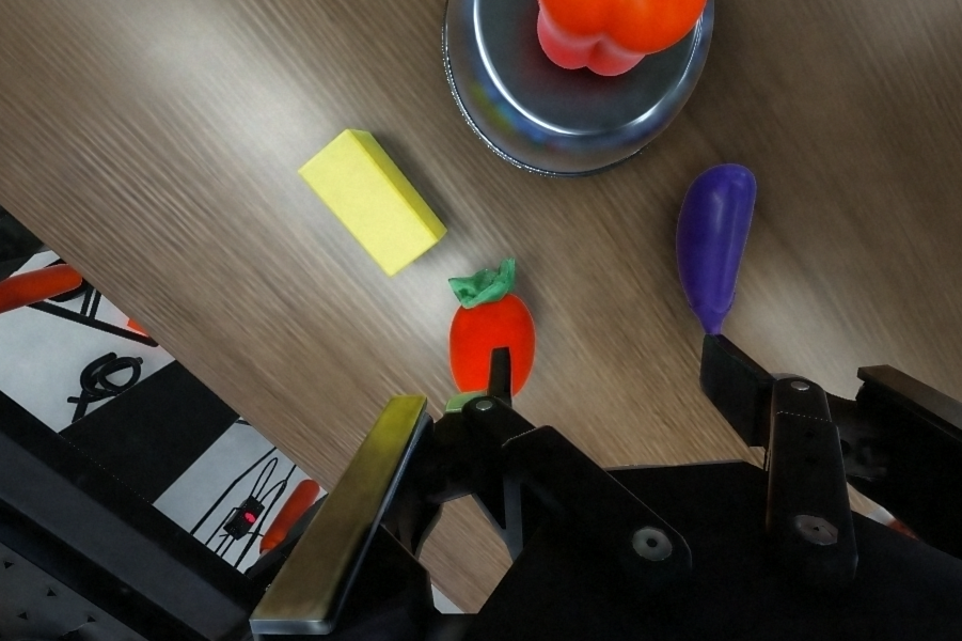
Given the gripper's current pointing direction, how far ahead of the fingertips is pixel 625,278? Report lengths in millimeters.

77 mm

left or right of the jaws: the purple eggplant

right

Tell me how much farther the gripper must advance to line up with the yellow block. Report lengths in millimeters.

48 mm

